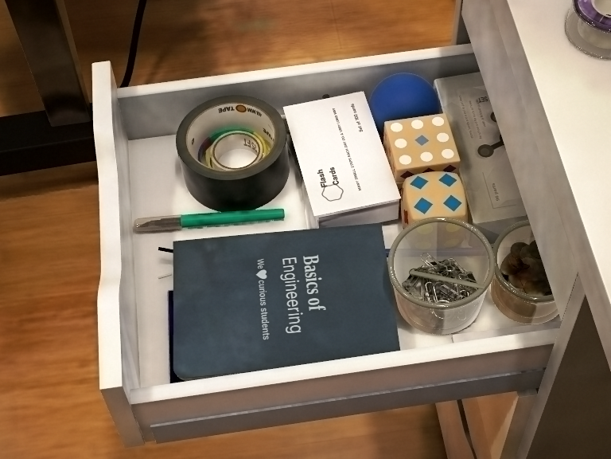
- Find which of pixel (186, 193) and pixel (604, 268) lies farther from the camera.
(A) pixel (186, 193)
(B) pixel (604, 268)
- A
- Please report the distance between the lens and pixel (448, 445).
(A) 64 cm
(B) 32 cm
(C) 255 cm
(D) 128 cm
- D
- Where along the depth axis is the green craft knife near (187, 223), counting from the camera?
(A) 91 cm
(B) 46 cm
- A
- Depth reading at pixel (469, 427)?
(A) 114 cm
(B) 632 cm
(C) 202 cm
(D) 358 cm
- A
